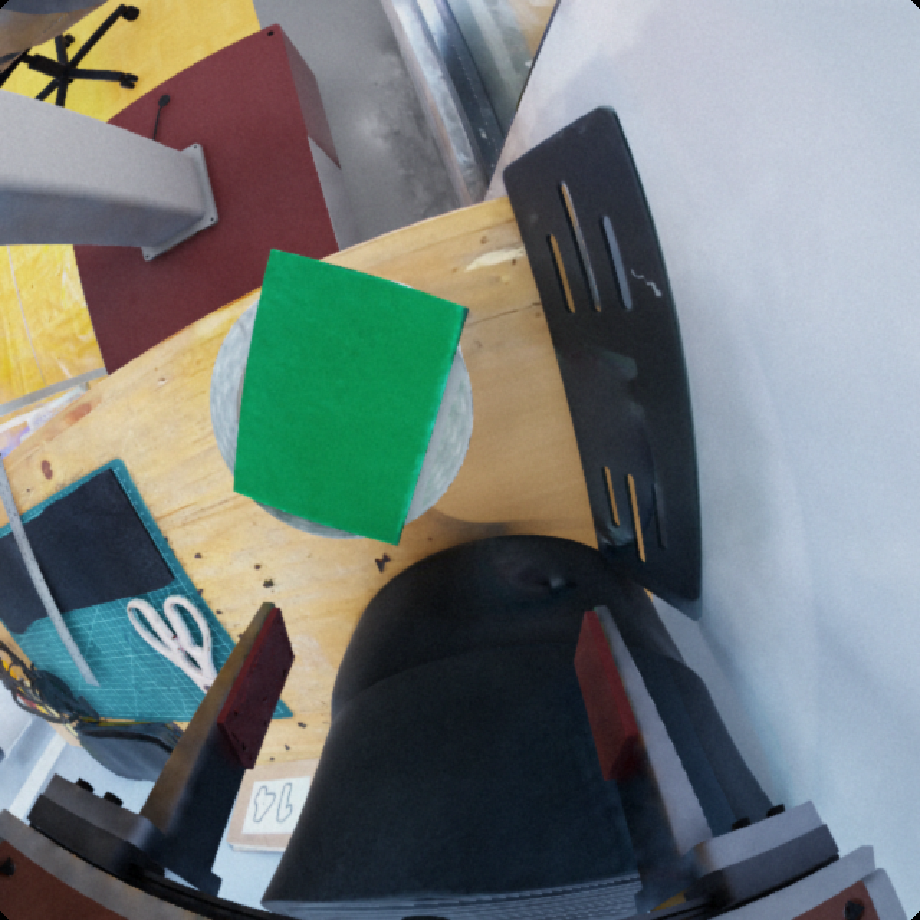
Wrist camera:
gripper line to the tape roll seen at (452, 421), vertical (wrist cam): Up 0.04 m.
Wrist-cam up/down from the gripper's centerline toward the black slotted panel seen at (649, 416): Up.
TCP lateral offset to the black sheet seen at (94, 558): Left 0.33 m.
tool tip to the black sheet seen at (94, 558) along axis: 0.16 m.
the black slotted panel seen at (649, 416) left/right from fingers: Right 0.10 m.
the spot at (419, 571) distance (gripper tips): 0.18 m.
the spot at (631, 604) horizontal side vs hand: Right.
